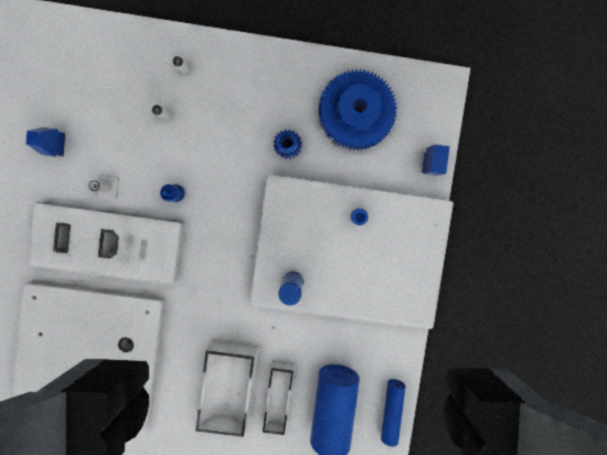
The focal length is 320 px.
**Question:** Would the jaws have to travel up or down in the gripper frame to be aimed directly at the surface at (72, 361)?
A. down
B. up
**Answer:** A

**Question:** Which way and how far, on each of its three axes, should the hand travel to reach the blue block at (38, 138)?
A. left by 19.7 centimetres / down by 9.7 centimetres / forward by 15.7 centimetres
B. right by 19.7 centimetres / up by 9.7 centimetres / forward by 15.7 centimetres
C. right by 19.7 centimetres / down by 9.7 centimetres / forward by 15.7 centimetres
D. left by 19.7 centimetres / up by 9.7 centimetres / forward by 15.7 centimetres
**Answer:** D

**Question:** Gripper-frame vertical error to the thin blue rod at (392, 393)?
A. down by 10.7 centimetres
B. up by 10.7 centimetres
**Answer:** A

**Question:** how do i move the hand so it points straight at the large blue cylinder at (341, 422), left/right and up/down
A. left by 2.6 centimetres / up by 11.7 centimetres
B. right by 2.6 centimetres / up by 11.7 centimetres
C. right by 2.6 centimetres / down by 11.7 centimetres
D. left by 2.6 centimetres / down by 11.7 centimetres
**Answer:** C

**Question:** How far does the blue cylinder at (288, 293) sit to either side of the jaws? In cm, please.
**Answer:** Left by 1.3 centimetres.

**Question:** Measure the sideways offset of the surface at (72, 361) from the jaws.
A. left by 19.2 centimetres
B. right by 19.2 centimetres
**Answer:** A

